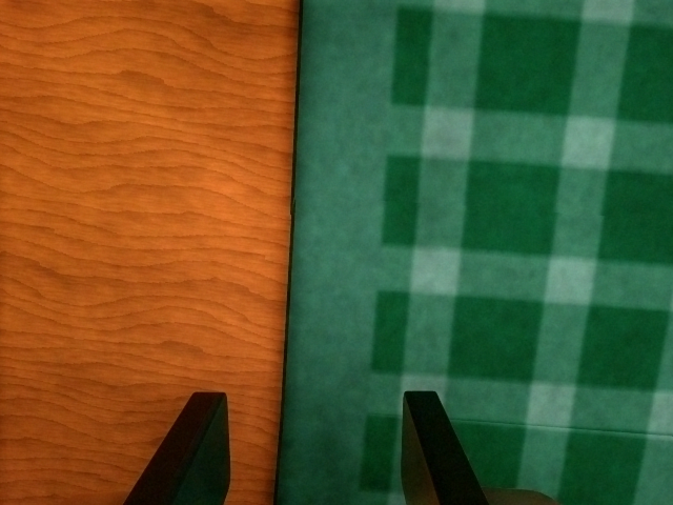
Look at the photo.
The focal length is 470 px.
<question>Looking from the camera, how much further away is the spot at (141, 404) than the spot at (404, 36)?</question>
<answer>2.1 cm</answer>
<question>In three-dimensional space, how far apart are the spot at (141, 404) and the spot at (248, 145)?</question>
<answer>9.0 cm</answer>
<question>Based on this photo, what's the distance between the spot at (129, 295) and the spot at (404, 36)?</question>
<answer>11.2 cm</answer>
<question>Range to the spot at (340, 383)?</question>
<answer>14.8 cm</answer>
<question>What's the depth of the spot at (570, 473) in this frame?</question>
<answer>15.4 cm</answer>
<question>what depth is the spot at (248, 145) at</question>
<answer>14.1 cm</answer>
